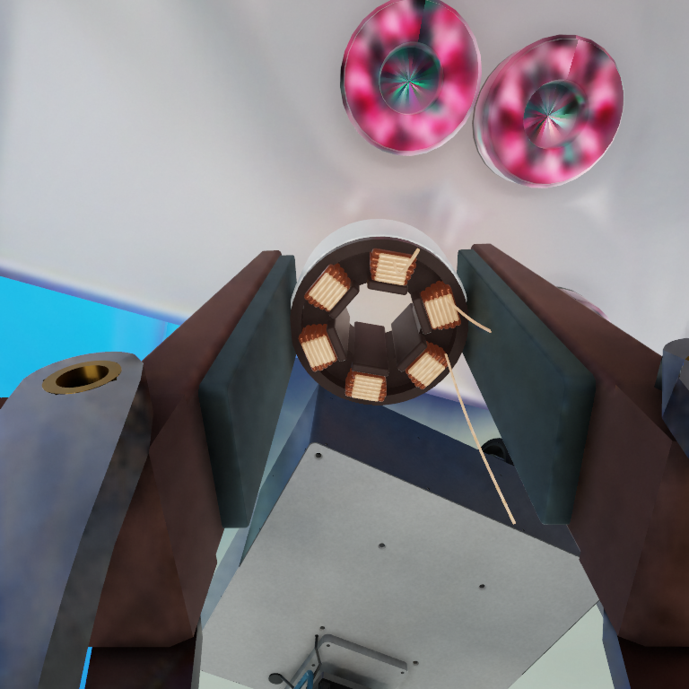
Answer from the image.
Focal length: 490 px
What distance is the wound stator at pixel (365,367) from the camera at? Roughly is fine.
10 cm
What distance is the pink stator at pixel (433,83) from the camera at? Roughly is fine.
13 cm
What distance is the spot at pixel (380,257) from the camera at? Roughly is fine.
9 cm
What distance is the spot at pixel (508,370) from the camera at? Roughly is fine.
7 cm
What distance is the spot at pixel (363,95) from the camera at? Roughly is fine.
12 cm
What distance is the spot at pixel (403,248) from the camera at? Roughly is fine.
9 cm
